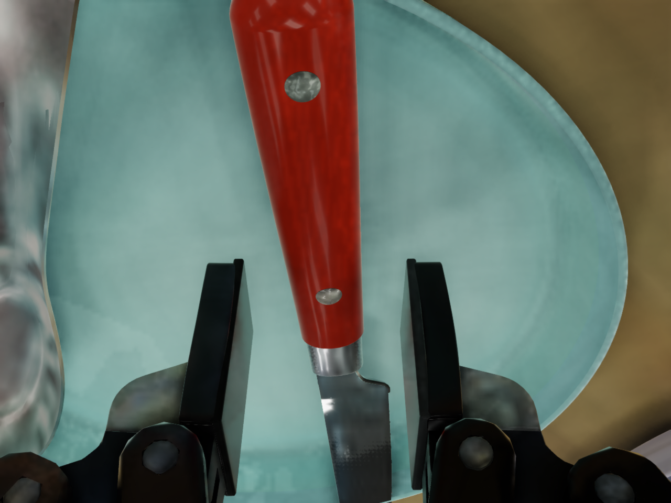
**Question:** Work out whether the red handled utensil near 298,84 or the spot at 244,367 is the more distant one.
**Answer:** the spot at 244,367

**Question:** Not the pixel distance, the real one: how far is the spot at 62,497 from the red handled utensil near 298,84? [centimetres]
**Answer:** 6.6 cm

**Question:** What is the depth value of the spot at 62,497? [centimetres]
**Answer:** 9.4 cm

